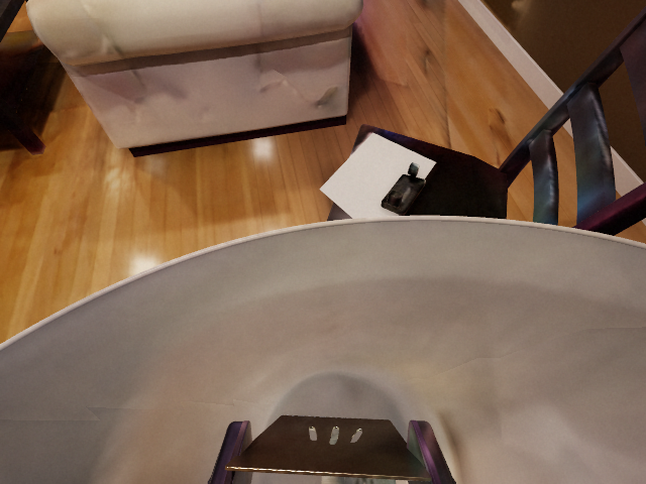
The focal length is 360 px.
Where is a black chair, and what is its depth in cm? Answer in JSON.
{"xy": [459, 171], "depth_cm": 97.5}
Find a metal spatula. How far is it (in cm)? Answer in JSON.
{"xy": [288, 455], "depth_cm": 10.4}
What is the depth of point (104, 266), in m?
1.355
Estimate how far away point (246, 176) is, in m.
1.582
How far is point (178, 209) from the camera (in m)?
1.494
